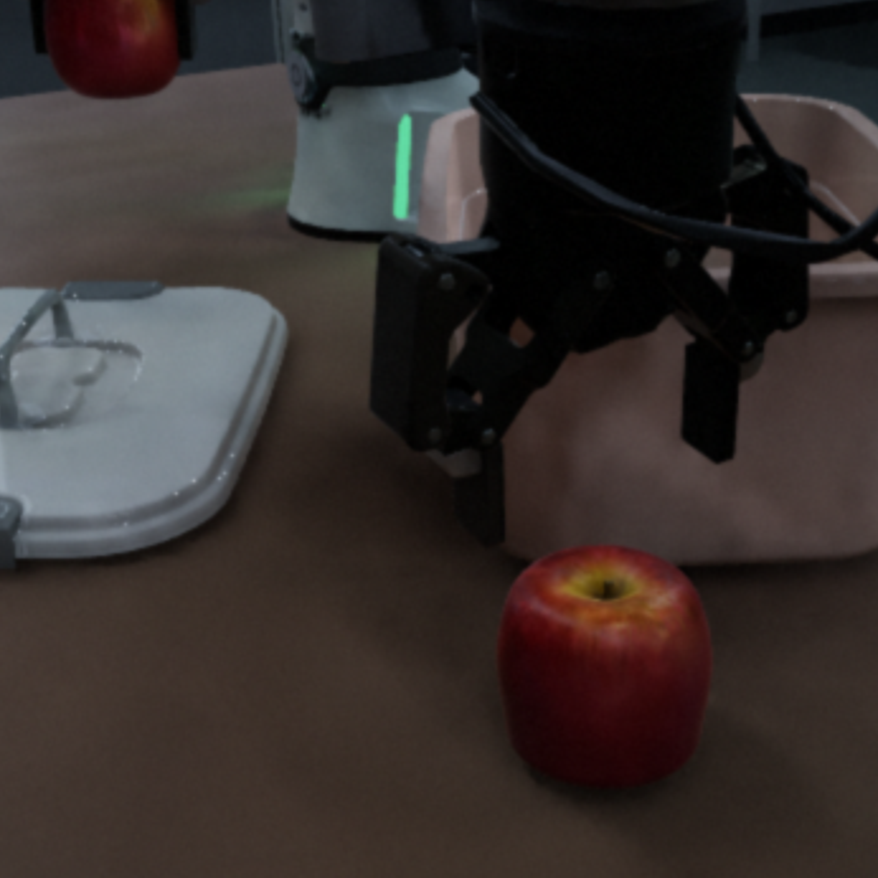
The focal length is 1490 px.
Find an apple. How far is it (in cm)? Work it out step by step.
Location: (628, 622)
Opposite edges: (603, 546), (603, 789)
Size in the image = 789 − 546 = 243 px
True size ≈ 8.3 cm
Depth = focal length × true size / size in the image = 1490 × 8.3 / 243 = 50.9 cm
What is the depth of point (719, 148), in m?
0.417
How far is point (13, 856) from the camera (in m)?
0.492
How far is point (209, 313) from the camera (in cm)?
91.5
